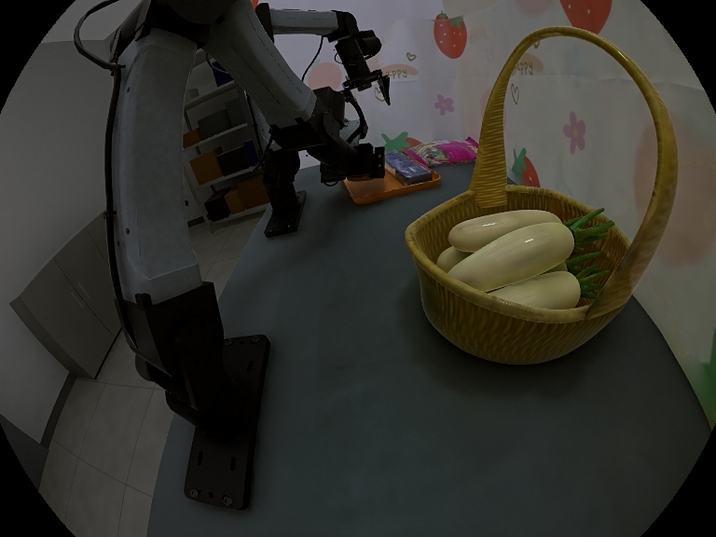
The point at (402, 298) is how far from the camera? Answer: The point at (402, 298) is at a depth of 32.5 centimetres.
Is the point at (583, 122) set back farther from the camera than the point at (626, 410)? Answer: yes
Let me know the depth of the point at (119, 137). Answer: From the lens, the point at (119, 137) is about 11.2 centimetres away.
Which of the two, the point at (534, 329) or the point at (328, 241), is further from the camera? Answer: For the point at (534, 329) versus the point at (328, 241), the deeper object is the point at (328, 241).
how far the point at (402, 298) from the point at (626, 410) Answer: The distance of the point at (402, 298) from the point at (626, 410) is about 29.2 centimetres.
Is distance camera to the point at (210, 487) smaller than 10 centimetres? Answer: no
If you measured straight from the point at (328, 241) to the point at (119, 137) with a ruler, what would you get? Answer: The point at (328, 241) and the point at (119, 137) sit about 37.1 centimetres from each other.
